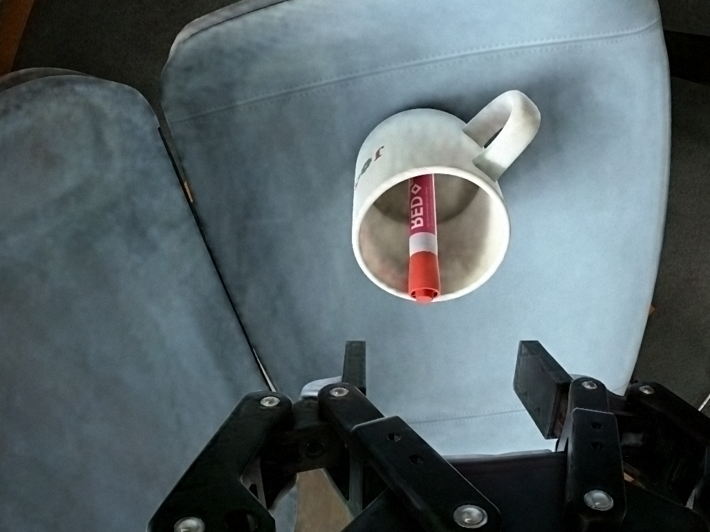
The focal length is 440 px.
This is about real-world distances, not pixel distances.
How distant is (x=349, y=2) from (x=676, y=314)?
1.317 m

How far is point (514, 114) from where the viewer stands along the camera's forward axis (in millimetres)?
216

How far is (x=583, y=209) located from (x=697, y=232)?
960 mm

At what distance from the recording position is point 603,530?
60 millimetres

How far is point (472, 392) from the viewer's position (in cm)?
42.6

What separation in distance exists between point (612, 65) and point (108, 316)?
39.5 centimetres

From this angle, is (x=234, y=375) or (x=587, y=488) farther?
(x=234, y=375)

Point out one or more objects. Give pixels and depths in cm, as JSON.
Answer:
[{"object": "marker", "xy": [418, 186], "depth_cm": 27.7}]

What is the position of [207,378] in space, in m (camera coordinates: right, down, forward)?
(-0.129, 0.098, 0.366)

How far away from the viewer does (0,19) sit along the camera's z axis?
2.509 ft

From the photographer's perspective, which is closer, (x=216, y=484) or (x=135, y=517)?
(x=216, y=484)

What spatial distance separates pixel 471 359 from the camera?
41.1 centimetres

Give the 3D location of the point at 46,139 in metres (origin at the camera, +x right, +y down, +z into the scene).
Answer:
(-0.171, -0.070, 0.198)

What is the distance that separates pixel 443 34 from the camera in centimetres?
25.2

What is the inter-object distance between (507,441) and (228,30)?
45.1cm

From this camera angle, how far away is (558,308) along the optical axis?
0.375 metres

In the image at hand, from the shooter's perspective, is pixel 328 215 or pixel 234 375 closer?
pixel 328 215

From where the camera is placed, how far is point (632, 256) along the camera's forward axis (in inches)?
13.62
